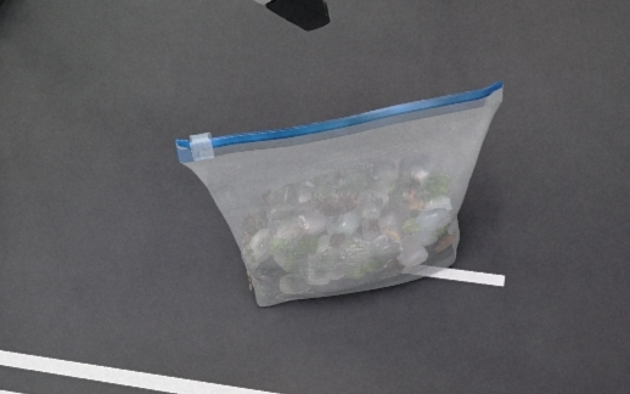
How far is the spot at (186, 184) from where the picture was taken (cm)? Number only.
65.4
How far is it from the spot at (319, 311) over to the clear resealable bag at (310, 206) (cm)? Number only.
9.7
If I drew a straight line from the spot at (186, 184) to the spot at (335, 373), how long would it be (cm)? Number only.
20.4
